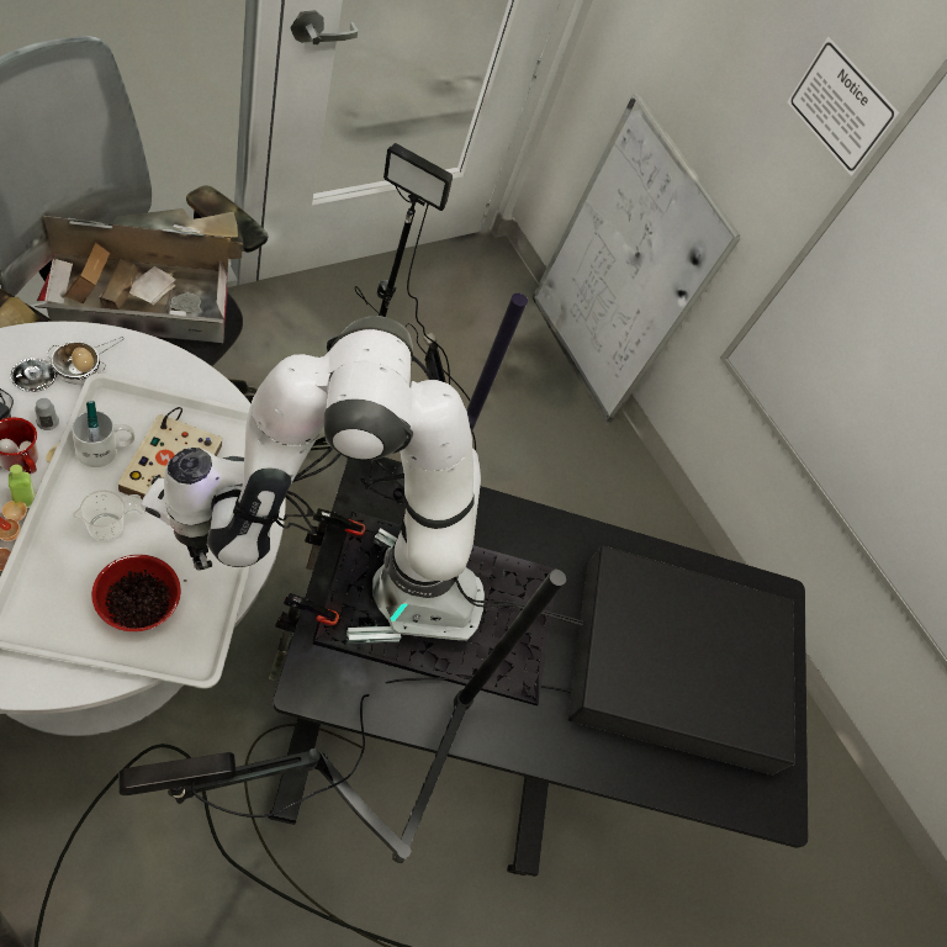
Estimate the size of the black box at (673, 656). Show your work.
Real size ≈ 45.2 cm
Opposite edges: (578, 631), (793, 688)
Size in pixels = √((793 − 578)² + (688 − 631)²) = 222 px
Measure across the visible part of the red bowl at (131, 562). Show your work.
Real size ≈ 16.5 cm
Opposite edges: (91, 593), (181, 593)
Size in pixels = 181 − 91 = 90 px
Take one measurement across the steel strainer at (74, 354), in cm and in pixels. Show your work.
Real size ≈ 8.1 cm
Opposite edges: (72, 341), (78, 377)
Size in pixels = √((78 − 72)² + (377 − 341)²) = 36 px
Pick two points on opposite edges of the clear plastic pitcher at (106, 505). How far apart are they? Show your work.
Real size ≈ 8.6 cm
Opposite edges: (94, 492), (123, 525)
Size in pixels = √((123 − 94)² + (525 − 492)²) = 44 px
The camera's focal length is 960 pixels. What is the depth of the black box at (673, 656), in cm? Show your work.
Distance from the camera = focal length × real size ÷ size in pixels = 960 × 45.2 ÷ 222 = 195.5 cm
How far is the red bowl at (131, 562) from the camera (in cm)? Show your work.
Distance from the camera = focal length × real size ÷ size in pixels = 960 × 16.5 ÷ 90 = 176.0 cm
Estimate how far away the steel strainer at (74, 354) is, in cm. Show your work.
Distance from the camera = focal length × real size ÷ size in pixels = 960 × 8.1 ÷ 36 = 216.0 cm
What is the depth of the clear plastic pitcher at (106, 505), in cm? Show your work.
Distance from the camera = focal length × real size ÷ size in pixels = 960 × 8.6 ÷ 44 = 187.6 cm
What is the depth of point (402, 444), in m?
1.329
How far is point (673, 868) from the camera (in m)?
2.637
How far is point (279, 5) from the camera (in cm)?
245.3
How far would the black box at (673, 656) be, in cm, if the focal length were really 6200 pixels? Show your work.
Distance from the camera = focal length × real size ÷ size in pixels = 6200 × 45.2 ÷ 222 = 1262.3 cm
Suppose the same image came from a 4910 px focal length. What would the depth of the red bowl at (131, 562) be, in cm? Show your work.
Distance from the camera = focal length × real size ÷ size in pixels = 4910 × 16.5 ÷ 90 = 900.2 cm
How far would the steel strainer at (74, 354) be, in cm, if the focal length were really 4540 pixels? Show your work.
Distance from the camera = focal length × real size ÷ size in pixels = 4540 × 8.1 ÷ 36 = 1021.5 cm
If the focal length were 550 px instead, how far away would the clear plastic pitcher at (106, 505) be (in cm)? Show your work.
Distance from the camera = focal length × real size ÷ size in pixels = 550 × 8.6 ÷ 44 = 107.5 cm
